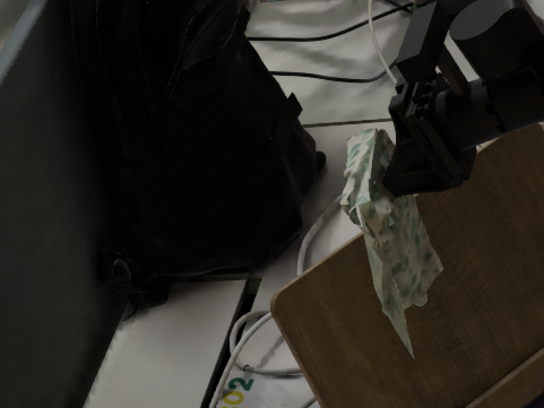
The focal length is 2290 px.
**Question:** Which is farther out, the surface at (516,129) or the surface at (191,136)?
1. the surface at (191,136)
2. the surface at (516,129)
**Answer:** 1

**Question:** Compute the depth of the surface at (523,356) in camera coordinates.
1. 6.14 m
2. 3.92 m
3. 1.60 m
4. 2.51 m
**Answer:** 4

**Question:** Camera distance of the black backpack located at (174,163)?
1. 11.41 m
2. 2.77 m
3. 1.37 m
4. 5.62 m
**Answer:** 2

**Question:** What's the depth of the surface at (171,366) in this frame?
1. 1.80 m
2. 4.13 m
3. 2.72 m
**Answer:** 3

**Question:** Which object has the greater depth, the surface at (7,140) or the surface at (482,67)?
1. the surface at (7,140)
2. the surface at (482,67)
**Answer:** 1

**Question:** Depth to the surface at (113,252), please.
1. 0.78 m
2. 1.84 m
3. 2.82 m
4. 1.20 m
**Answer:** 3

